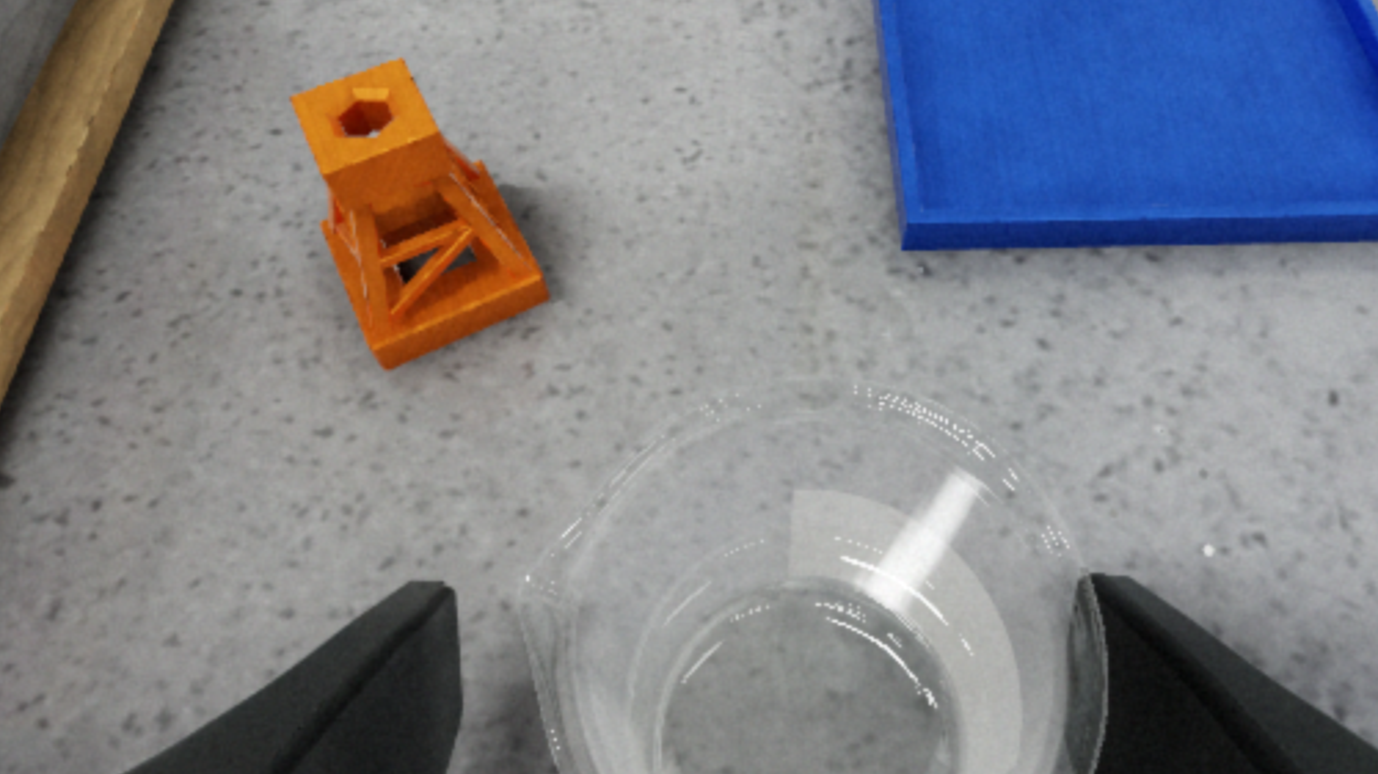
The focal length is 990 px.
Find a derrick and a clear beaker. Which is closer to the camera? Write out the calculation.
Derrick: at (414, 213), depth ~ 17.4 cm
Clear beaker: at (861, 612), depth ~ 11.9 cm
Compare the depths: 11.9 < 17.4
Answer: clear beaker
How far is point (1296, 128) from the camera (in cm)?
19.2
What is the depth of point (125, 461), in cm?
15.8
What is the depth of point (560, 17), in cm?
21.4
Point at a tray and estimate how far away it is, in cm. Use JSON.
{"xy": [1202, 28], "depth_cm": 20.7}
